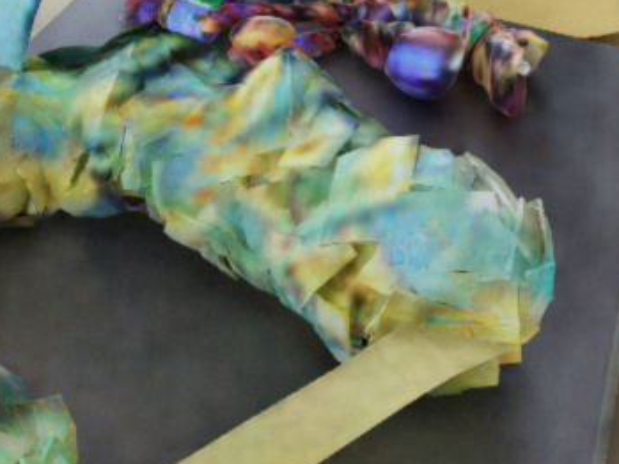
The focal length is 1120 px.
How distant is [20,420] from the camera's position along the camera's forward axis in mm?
238

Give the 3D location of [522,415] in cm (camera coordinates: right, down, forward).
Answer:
(5.9, 5.1, 32.8)

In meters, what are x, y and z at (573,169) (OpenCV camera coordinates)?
(0.095, -0.023, 0.420)

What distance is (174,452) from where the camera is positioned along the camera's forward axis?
11.95 inches

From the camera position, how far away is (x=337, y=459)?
1.012ft

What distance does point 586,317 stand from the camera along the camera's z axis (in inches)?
14.21

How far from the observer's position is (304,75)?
1.117 ft

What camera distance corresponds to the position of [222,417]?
315 mm

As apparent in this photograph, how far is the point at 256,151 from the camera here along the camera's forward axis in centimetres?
33.8

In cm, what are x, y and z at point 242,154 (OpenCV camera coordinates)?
(-2.1, -2.3, 34.0)

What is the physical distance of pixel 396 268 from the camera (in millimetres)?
310

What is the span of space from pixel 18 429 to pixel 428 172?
0.442ft

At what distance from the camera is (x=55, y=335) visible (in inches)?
12.98
